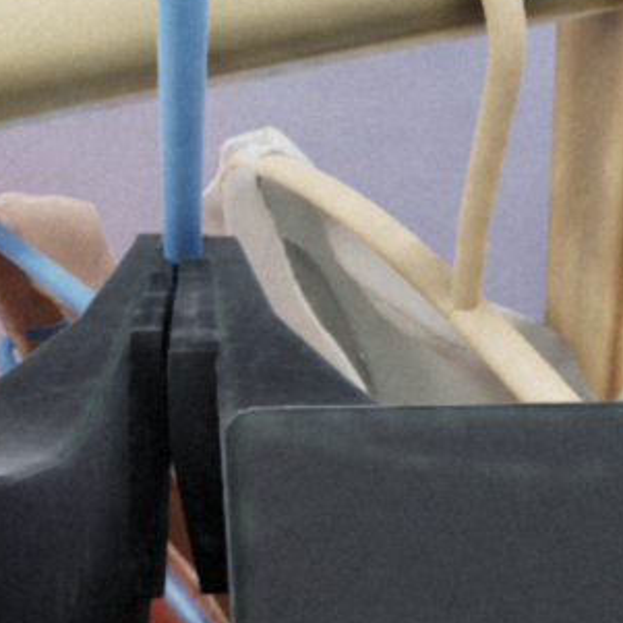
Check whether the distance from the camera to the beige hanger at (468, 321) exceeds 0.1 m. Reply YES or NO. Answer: YES.
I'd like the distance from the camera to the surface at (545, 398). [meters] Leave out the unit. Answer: 0.230
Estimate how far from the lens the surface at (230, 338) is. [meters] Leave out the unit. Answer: 0.104
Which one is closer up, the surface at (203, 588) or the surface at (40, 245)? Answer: surface at (203, 588)
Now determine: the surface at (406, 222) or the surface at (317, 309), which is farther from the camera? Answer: surface at (406, 222)
